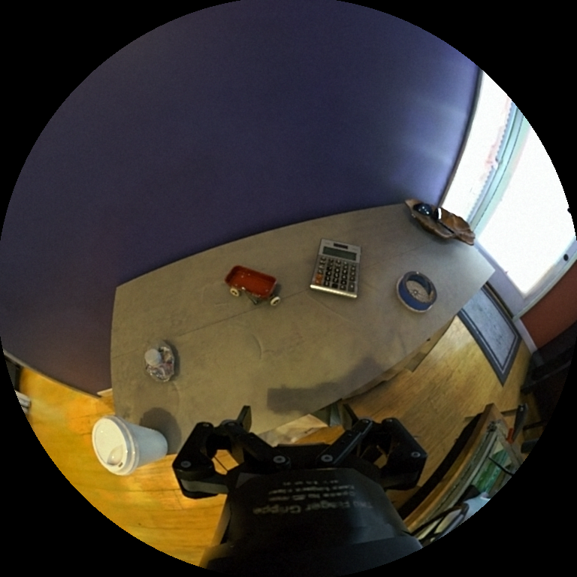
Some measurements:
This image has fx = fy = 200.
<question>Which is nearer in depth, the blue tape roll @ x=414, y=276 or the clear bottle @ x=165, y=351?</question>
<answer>the clear bottle</answer>
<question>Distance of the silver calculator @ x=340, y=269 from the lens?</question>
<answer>17 inches</answer>
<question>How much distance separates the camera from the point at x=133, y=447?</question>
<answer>6 inches</answer>
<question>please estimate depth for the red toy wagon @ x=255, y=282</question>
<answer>16 inches</answer>
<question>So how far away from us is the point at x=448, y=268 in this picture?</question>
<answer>18 inches</answer>
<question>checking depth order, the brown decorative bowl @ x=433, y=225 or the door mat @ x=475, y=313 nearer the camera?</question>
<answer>the brown decorative bowl</answer>
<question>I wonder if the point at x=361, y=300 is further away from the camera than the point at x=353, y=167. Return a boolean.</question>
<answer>false</answer>
